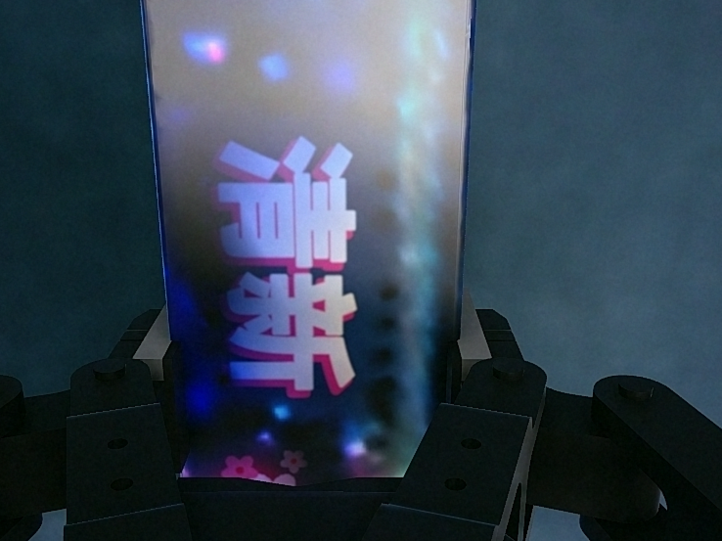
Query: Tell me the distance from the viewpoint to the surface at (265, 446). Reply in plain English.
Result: I'd say 15.3 cm.
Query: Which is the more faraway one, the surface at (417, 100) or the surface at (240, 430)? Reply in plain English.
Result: The surface at (240, 430).
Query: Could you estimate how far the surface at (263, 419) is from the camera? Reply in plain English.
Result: Close to 15.1 cm.
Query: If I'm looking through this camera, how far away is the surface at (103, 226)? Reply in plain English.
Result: The surface at (103, 226) sits about 22.4 cm away.
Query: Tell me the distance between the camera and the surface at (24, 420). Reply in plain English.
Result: The camera is 12.8 cm from the surface at (24, 420).
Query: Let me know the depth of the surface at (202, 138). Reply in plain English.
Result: I'd estimate 13.4 cm.
